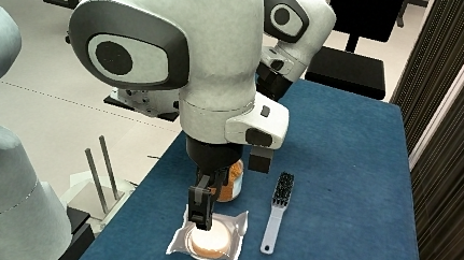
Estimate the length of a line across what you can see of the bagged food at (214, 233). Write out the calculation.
Real size ≈ 11.7 cm
Edges: (181, 226), (242, 240)
Apparent size = sqrt((242 - 181)^2 + (240 - 226)^2) = 63 px
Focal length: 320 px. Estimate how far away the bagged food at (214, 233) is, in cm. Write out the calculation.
Depth = focal length * real size / apparent size = 320 * 11.7 / 63 = 59.4 cm
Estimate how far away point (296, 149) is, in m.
0.855
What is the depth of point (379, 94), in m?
1.681
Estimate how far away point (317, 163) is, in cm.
82.6
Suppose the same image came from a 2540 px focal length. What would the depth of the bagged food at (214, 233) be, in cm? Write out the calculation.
Depth = focal length * real size / apparent size = 2540 * 11.7 / 63 = 471.7 cm
